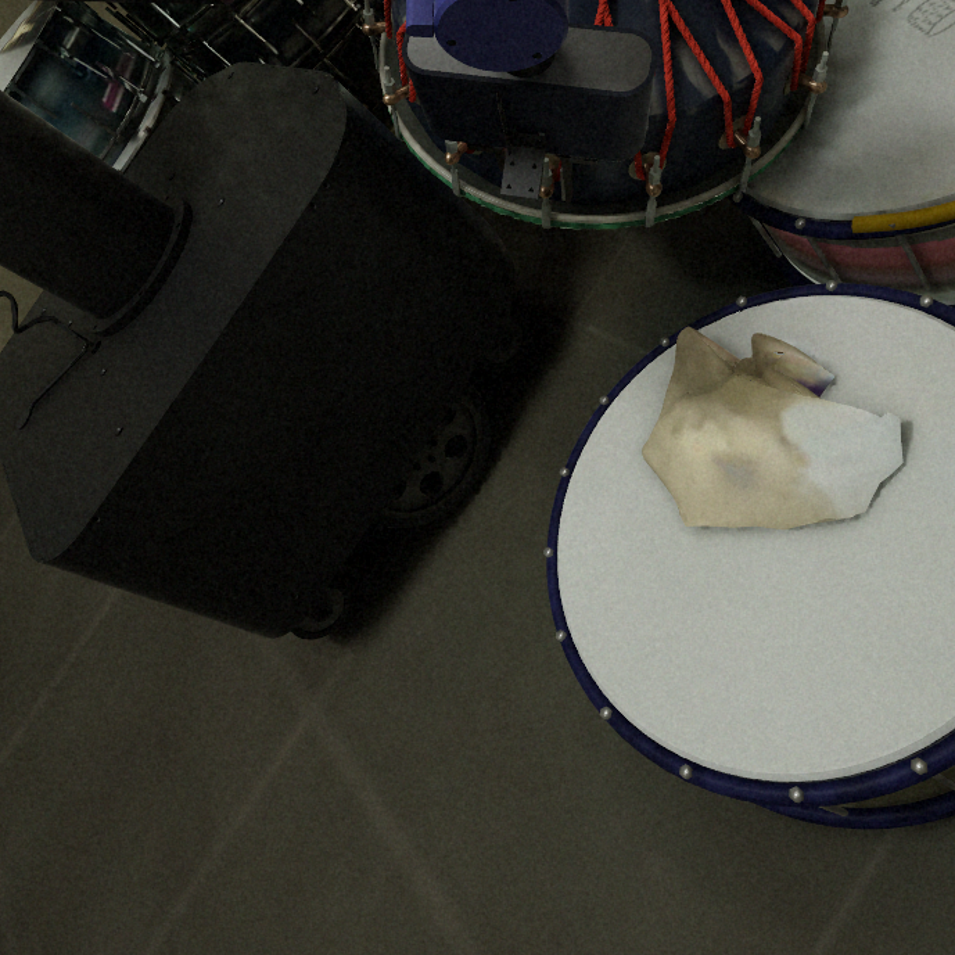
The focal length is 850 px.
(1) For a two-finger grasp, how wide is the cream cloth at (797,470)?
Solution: 189 mm
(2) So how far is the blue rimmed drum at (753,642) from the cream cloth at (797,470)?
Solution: 128 mm
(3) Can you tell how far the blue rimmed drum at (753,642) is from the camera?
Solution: 612 mm
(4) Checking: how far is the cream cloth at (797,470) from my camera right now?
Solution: 623 mm
